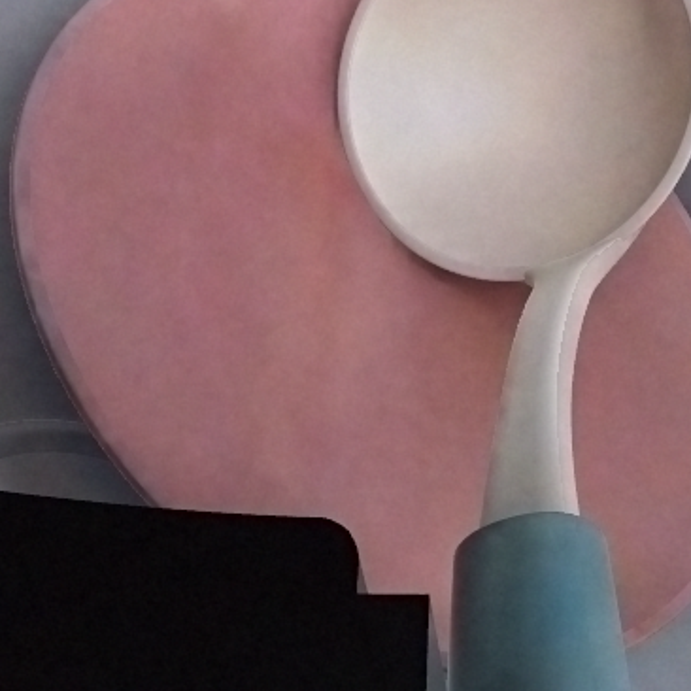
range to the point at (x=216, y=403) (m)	0.134
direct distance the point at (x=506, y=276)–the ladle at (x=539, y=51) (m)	0.033
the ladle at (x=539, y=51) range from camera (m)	0.165
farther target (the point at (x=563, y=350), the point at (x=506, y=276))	point at (x=506, y=276)
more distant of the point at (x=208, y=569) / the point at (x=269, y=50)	point at (x=269, y=50)
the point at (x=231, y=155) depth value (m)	0.154
